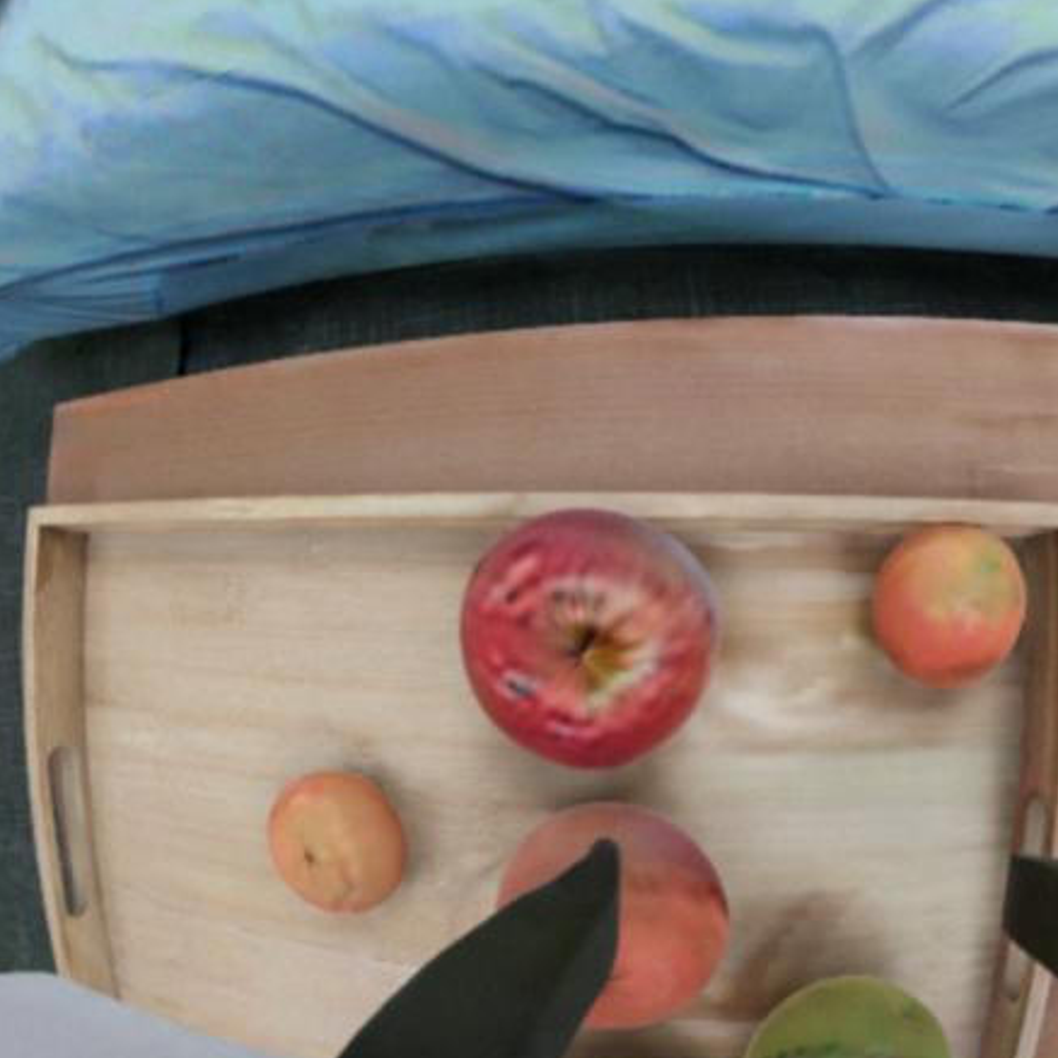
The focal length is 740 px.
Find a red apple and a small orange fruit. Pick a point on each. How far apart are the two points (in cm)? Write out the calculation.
Red apple: pixel (564, 607), depth ≈ 18.8 cm
Small orange fruit: pixel (327, 817), depth ≈ 22.3 cm
Gap in the image plane ≈ 11.1 cm
Depth gap = 22.3 - 18.8 = 3.5 cm
Total distance = sqrt(gap in the image plane^2 + depth gap^2) = sqrt(11.1^2 + 3.5^2) = 11.6 cm
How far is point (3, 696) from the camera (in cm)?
79.3
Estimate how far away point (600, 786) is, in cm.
25.8
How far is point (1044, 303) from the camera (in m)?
0.74
